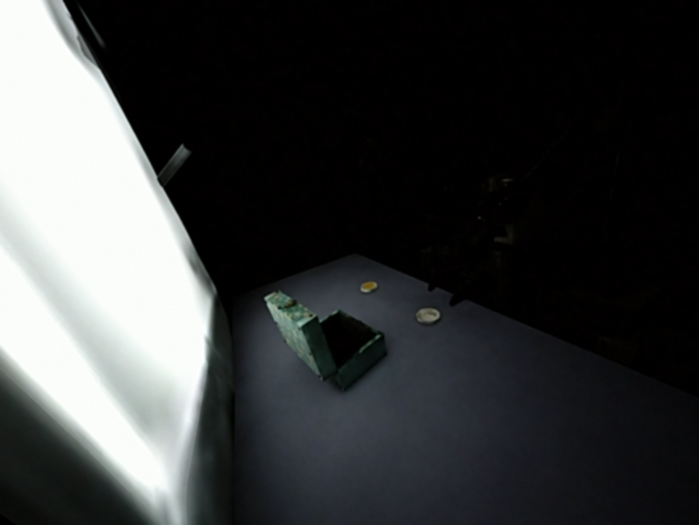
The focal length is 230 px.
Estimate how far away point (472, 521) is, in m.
0.25
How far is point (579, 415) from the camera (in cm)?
32.0
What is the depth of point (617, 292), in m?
0.52
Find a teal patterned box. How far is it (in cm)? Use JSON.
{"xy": [336, 338], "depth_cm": 56.9}
